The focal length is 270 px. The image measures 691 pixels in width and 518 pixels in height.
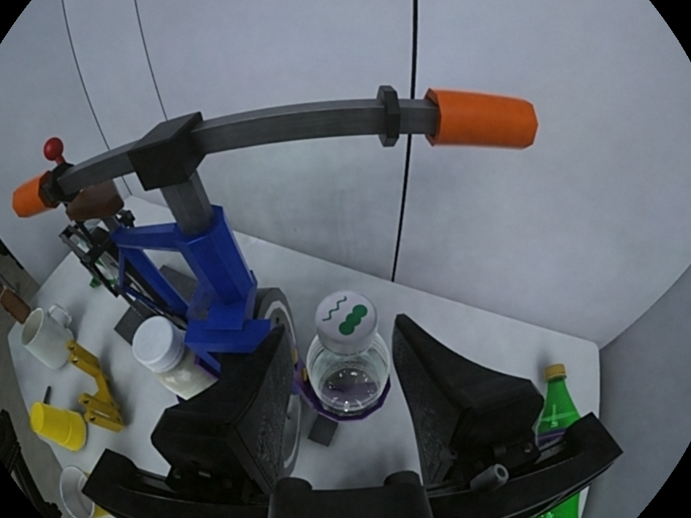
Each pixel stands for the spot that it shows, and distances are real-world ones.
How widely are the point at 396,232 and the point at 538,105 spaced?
22.4 cm

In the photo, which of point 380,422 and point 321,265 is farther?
point 321,265

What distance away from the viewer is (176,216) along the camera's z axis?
10.5cm

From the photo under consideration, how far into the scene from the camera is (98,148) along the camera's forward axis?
49.8 centimetres

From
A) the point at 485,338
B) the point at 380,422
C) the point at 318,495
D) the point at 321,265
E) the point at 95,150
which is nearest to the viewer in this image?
the point at 318,495

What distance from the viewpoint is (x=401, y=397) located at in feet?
0.98

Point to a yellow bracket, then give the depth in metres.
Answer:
[114,420], 0.227 metres

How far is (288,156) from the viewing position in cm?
32.3

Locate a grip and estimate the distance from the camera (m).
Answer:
(467, 129), 0.092 m

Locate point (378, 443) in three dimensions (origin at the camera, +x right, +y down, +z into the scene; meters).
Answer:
(0.038, 0.211, 0.263)

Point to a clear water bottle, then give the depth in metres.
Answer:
(355,354), 0.131 metres

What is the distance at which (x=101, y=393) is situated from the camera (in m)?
0.26

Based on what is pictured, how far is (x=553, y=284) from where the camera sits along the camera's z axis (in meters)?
0.28

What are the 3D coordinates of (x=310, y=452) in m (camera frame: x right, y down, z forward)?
(-0.039, 0.221, 0.258)

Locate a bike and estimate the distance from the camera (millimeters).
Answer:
[241,319], 143 millimeters

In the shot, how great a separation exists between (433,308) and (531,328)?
6.39 inches

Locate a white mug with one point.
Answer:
(42, 333)

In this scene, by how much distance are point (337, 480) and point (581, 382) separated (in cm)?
36.1

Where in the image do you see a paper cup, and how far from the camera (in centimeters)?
(79, 422), 22.6 centimeters

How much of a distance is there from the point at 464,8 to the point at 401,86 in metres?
0.09

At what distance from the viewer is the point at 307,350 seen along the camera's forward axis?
13.63 inches

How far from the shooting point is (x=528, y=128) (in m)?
0.09

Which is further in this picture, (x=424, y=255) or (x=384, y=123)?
(x=424, y=255)
